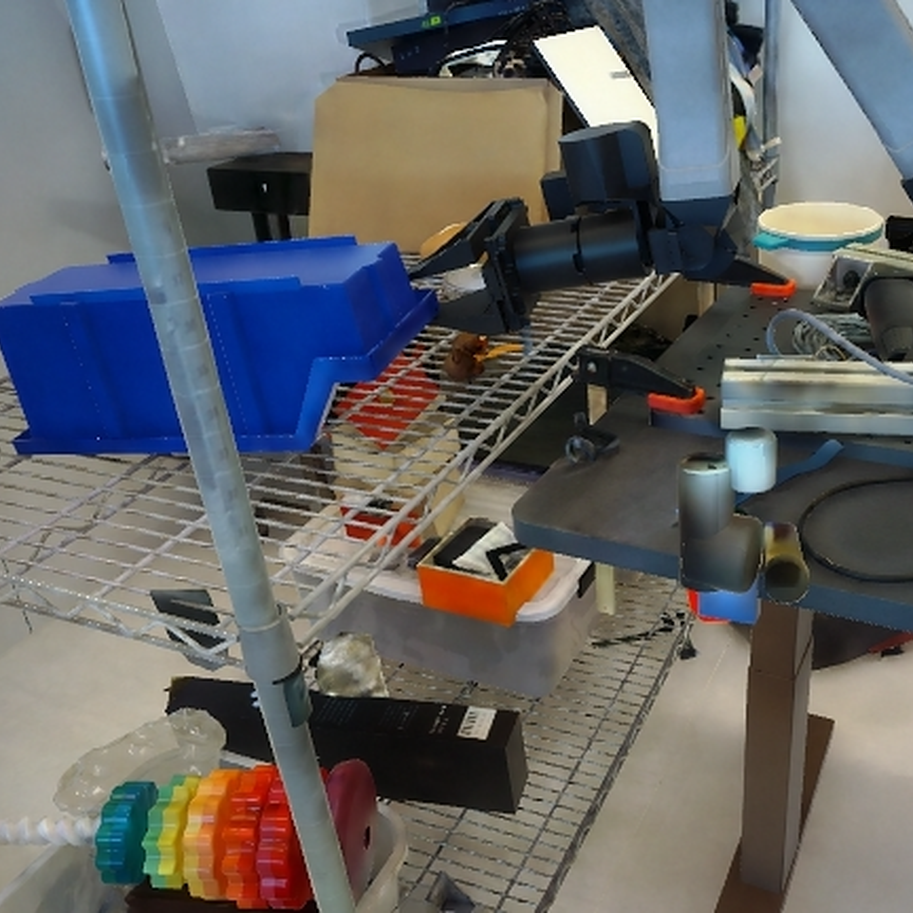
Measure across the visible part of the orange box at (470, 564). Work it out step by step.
True size ≈ 16.0 cm
Opposite edges: (427, 554), (542, 583)
Size in pixels = √((542 − 427)² + (583 − 554)²) = 119 px
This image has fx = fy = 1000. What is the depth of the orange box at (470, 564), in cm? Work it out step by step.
Depth = focal length × true size ÷ size in pixels = 1000 × 16.0 ÷ 119 = 134.5 cm
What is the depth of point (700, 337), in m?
0.917
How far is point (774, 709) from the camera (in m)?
1.031
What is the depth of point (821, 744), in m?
1.357
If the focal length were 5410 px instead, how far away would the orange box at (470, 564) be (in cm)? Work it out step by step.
Depth = focal length × true size ÷ size in pixels = 5410 × 16.0 ÷ 119 = 727.4 cm
